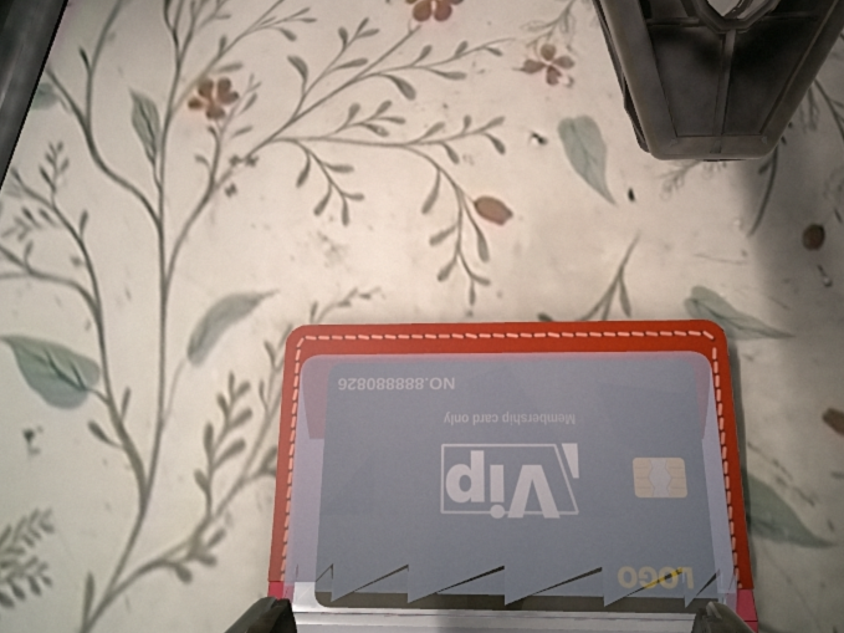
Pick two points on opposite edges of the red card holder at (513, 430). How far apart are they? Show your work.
Real size ≈ 10.5 cm
Edge pixels: (274, 496), (743, 496)
Size in the image = 743 - 274 = 469 px
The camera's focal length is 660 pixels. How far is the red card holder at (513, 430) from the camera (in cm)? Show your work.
Distance from the camera = focal length * real size / size in the image = 660 * 10.5 / 469 = 14.8 cm
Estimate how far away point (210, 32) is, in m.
0.218
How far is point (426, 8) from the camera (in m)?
0.216
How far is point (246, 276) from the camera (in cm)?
18.2
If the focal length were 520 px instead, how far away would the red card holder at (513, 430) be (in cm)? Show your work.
Distance from the camera = focal length * real size / size in the image = 520 * 10.5 / 469 = 11.6 cm
